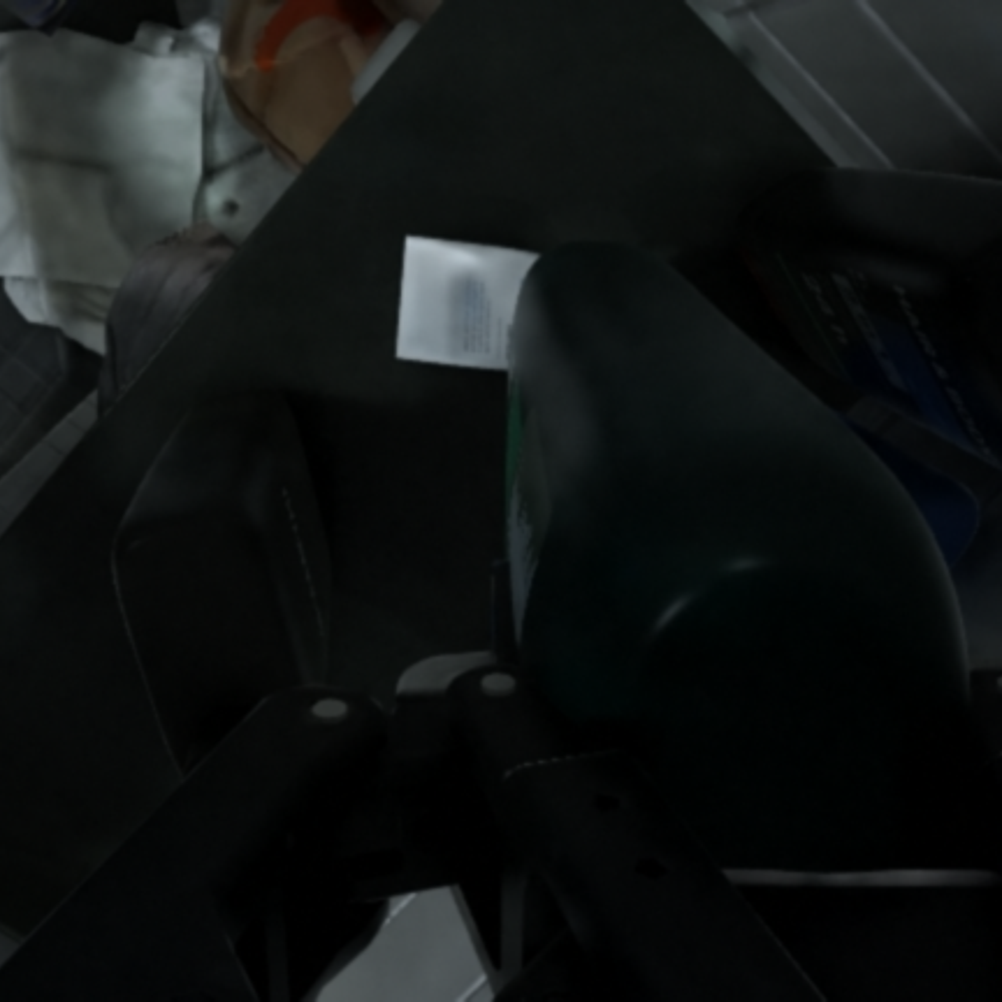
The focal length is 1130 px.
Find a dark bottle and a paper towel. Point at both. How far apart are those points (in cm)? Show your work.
Dark bottle: pixel (223, 615), depth ≈ 28.5 cm
Paper towel: pixel (70, 135), depth ≈ 119.0 cm
Offset across the image ≈ 53.0 cm
Depth offset = 119.0 - 28.5 = 90.5 cm
Straight-line distance = sqrt(offset across the image^2 + depth offset^2) = sqrt(53.0^2 + 90.5^2) = 104.9 cm
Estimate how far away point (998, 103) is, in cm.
27.8
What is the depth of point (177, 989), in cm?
8.1
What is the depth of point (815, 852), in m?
0.118
